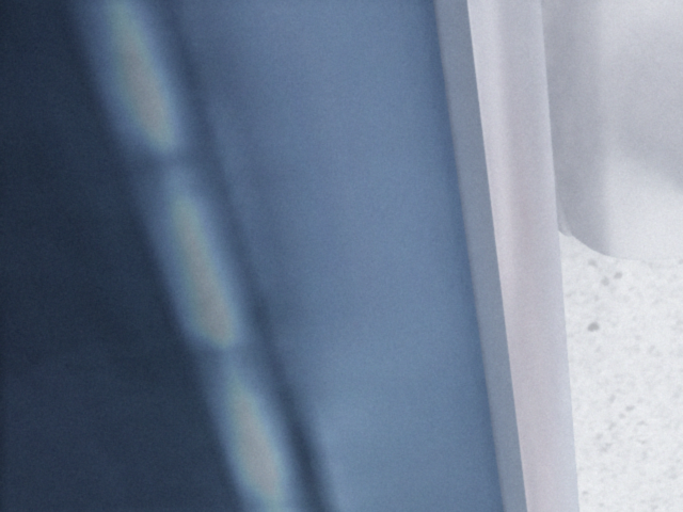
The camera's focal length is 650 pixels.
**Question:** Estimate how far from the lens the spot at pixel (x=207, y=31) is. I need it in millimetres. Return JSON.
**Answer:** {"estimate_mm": 277}

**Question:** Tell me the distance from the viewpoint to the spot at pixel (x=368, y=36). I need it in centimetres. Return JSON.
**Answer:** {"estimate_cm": 27.4}

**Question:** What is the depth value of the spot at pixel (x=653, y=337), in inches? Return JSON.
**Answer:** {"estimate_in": 39.9}

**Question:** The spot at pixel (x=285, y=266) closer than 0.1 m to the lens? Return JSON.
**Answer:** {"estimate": false}

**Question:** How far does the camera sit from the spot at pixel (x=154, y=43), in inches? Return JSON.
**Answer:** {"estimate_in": 11.0}

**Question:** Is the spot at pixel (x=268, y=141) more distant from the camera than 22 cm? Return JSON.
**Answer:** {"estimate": true}

